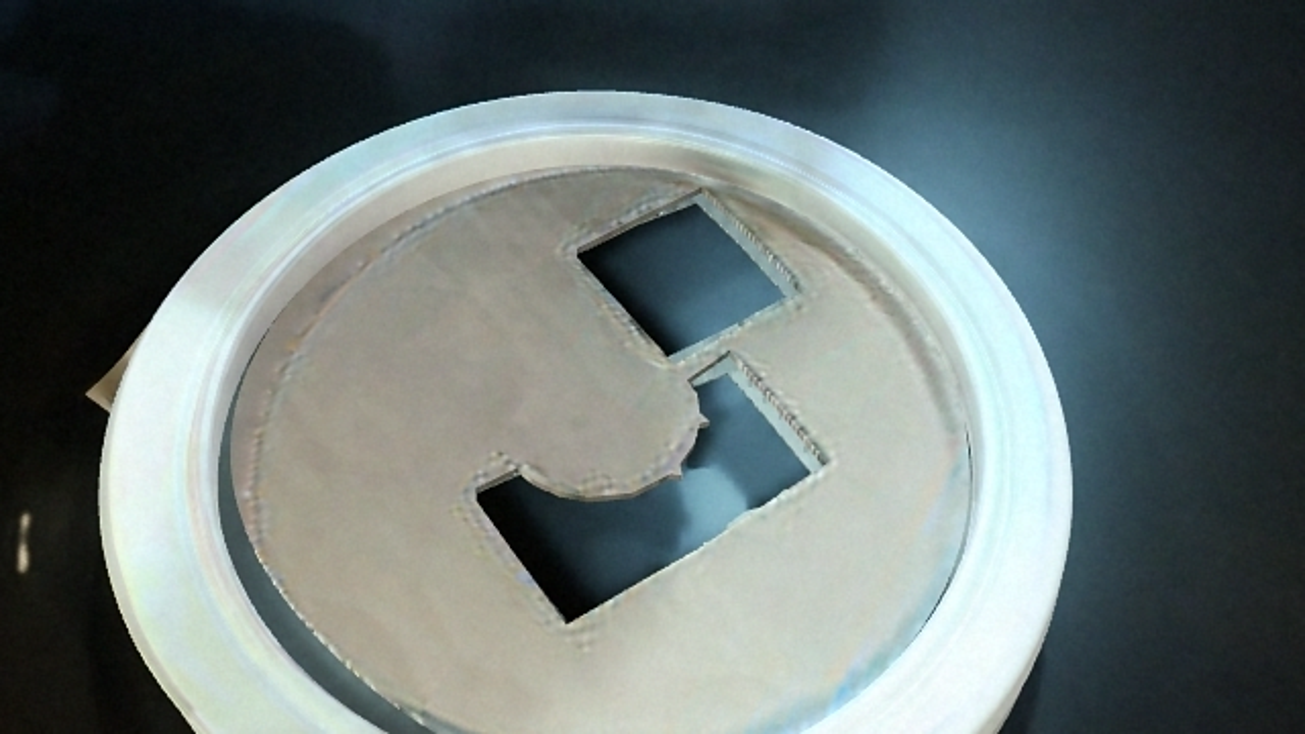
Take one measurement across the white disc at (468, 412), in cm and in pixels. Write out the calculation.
Actual size ≈ 18.1 cm
Edges: (110, 412), (1062, 412)
Size in the image = 1062 - 110 = 952 px
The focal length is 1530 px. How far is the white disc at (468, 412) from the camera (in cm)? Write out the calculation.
Distance = focal length * actual size / size in the image = 1530 * 18.1 / 952 = 29.1 cm
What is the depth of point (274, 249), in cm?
31.5
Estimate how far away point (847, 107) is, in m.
0.380
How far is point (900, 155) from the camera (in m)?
0.370
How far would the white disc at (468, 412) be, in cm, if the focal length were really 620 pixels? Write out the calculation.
Distance = focal length * actual size / size in the image = 620 * 18.1 / 952 = 11.8 cm
